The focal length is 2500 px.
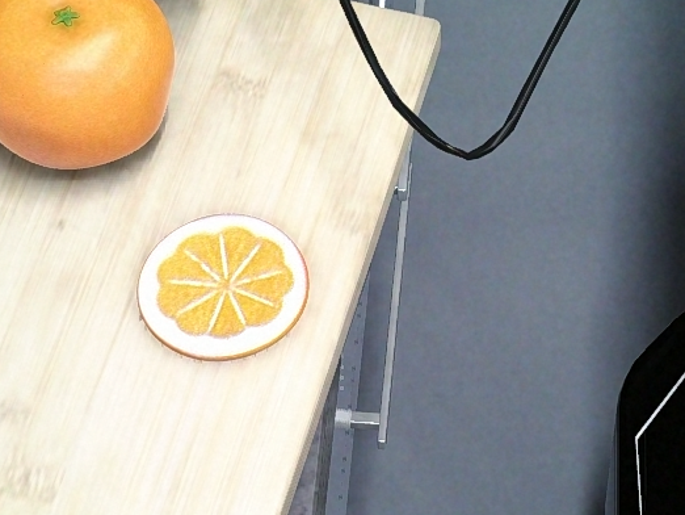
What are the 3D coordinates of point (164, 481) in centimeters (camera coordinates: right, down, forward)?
(-5.7, 7.2, 80.6)

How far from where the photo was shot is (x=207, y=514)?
2.622ft

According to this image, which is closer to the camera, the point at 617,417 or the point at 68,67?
the point at 68,67

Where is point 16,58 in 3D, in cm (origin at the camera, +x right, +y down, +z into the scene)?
(-10.9, -6.6, 83.4)

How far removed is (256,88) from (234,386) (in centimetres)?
12.3

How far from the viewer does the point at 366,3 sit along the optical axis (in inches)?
36.71

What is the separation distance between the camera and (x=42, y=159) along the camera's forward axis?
85.4cm

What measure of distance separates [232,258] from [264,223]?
17mm

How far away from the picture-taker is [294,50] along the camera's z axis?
2.954ft

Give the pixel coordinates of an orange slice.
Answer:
(242, 294)

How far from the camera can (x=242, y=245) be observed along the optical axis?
851mm

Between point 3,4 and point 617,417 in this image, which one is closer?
point 3,4

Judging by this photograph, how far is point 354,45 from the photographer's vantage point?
2.957 ft

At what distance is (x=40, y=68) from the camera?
2.730 feet

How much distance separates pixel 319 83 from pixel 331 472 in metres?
0.283

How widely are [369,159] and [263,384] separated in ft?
0.318

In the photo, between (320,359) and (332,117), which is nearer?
(320,359)

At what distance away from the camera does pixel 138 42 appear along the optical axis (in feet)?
2.757
